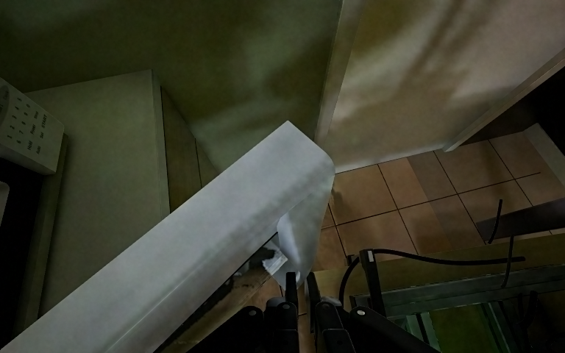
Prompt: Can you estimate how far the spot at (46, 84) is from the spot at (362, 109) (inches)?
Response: 33.1 inches

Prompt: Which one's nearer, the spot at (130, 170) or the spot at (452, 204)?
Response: The spot at (130, 170)

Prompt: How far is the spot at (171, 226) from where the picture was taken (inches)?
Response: 2.6 inches

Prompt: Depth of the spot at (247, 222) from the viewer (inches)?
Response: 2.7 inches

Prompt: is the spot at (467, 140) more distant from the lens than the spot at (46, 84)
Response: Yep

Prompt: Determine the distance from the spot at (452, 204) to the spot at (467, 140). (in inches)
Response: 15.7 inches

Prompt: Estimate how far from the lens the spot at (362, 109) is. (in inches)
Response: 33.8 inches

